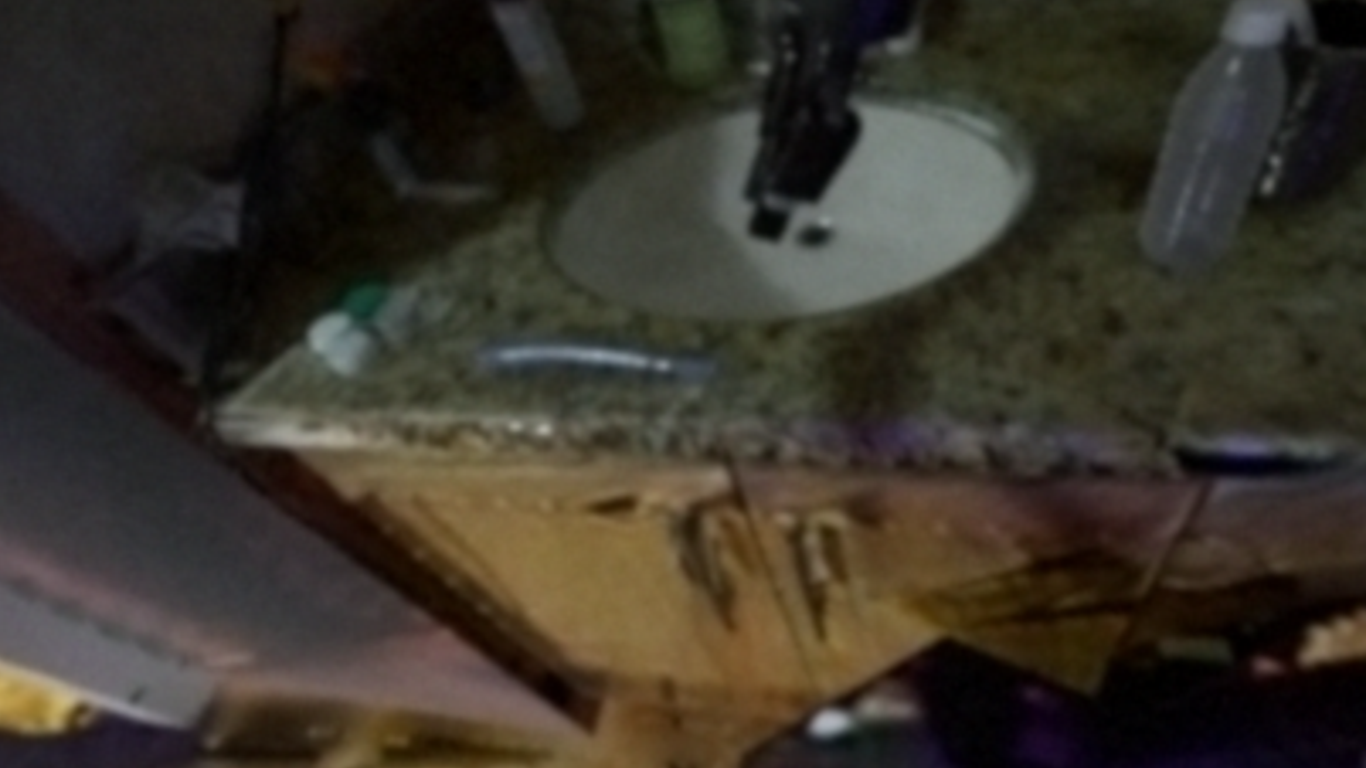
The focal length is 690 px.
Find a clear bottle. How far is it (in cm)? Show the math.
Position in the image: (1197, 236)
Edges: (1175, 268), (1249, 44)
Span in the image = √((1249 − 1175)² + (268 − 44)²) = 236 px
Actual span ≈ 13.6 cm
Depth = focal length × actual span / span in the image = 690 × 13.6 / 236 = 39.8 cm
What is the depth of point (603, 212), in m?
0.718
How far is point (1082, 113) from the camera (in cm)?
59.3
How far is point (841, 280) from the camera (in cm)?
73.3
